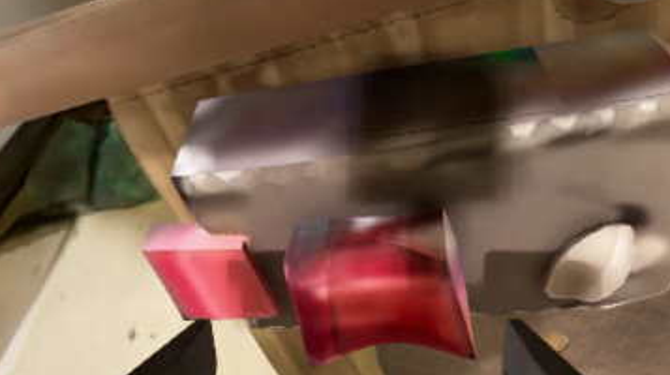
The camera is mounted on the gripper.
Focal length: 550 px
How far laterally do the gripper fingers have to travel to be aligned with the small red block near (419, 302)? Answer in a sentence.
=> The side-to-side move that centers the gripper on the small red block near (419, 302) is 1.5 cm to the right.
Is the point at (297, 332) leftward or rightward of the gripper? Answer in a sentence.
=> With respect to the fingers, the point at (297, 332) is located on the left.
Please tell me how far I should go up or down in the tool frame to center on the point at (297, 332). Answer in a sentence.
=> The up/down move of the end effector in its own frame that lines it up with the point at (297, 332) is 11.9 cm down.
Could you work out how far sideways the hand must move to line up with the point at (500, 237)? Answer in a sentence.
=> I need to move sideways to line up with the point at (500, 237), and the move is 4.3 cm to the right.
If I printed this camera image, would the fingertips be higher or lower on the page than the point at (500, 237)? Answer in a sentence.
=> The fingertips are lower in the camera image.
